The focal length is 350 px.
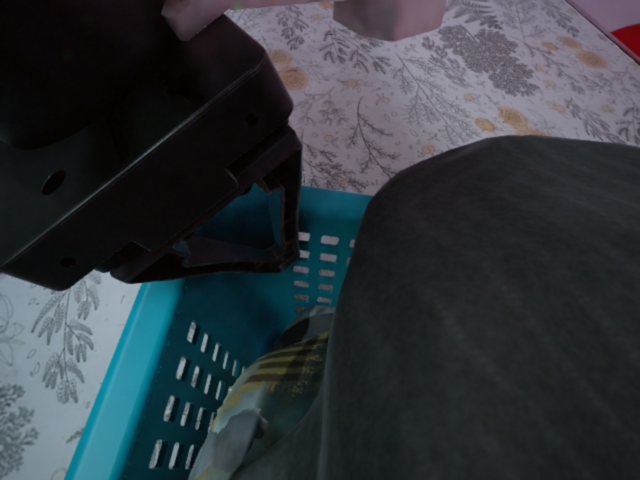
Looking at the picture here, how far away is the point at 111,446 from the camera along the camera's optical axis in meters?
0.10

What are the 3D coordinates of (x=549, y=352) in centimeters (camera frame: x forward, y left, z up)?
(5.5, -3.6, -1.7)

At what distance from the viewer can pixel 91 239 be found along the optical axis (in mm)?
67

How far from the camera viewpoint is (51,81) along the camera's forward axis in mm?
66

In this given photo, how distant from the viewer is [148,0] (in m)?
0.07

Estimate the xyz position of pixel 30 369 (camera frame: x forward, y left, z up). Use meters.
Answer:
(0.203, 0.166, -0.074)

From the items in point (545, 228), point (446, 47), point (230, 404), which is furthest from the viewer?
point (446, 47)

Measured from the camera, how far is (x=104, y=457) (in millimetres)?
96

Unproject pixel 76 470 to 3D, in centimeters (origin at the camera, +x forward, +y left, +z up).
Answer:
(9.4, 6.5, -6.2)

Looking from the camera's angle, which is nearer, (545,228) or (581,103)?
(545,228)

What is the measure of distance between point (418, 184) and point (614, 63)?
55.1cm

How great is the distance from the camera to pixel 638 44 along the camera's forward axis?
19.91 inches

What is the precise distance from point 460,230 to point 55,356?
238mm

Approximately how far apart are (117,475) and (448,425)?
0.306ft

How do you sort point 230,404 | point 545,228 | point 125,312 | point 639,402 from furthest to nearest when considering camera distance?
point 125,312 > point 230,404 > point 545,228 > point 639,402

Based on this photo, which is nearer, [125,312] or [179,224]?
[179,224]

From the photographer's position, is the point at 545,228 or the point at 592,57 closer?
the point at 545,228

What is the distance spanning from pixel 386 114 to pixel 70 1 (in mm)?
330

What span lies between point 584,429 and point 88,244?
0.09 m

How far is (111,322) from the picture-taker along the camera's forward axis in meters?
0.22

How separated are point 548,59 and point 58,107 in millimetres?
554

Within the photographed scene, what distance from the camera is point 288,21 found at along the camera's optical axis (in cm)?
43.6

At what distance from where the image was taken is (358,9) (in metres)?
0.11
